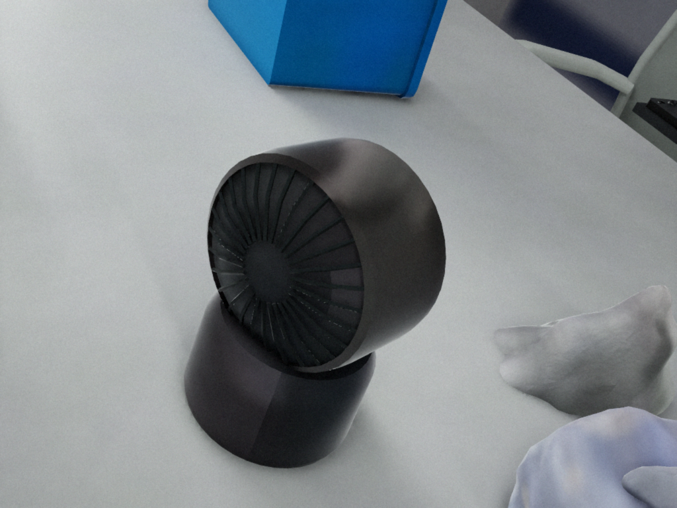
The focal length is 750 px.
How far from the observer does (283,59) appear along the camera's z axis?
61.5 cm

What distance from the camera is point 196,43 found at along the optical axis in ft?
2.13

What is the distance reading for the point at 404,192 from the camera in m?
0.28

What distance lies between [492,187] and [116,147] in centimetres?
30.0

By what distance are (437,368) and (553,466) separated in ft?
0.36

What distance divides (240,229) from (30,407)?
118mm

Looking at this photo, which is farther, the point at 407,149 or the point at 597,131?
the point at 597,131

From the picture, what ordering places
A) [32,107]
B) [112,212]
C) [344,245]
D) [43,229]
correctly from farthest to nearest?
[32,107] > [112,212] > [43,229] > [344,245]

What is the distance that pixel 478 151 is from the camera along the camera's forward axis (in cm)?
66.4

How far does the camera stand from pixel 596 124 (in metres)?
0.83

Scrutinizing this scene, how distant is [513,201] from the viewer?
23.91 inches

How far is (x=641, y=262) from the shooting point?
1.955 feet

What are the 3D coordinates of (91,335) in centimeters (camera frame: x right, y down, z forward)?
(-11.6, 3.8, 35.0)

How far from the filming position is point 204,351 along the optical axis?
1.043ft

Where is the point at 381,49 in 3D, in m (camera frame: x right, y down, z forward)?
(0.037, -0.177, 0.646)

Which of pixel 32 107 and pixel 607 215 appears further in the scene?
pixel 607 215

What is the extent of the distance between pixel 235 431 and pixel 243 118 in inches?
12.22

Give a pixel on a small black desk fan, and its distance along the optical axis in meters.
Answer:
(262,386), 0.300 meters
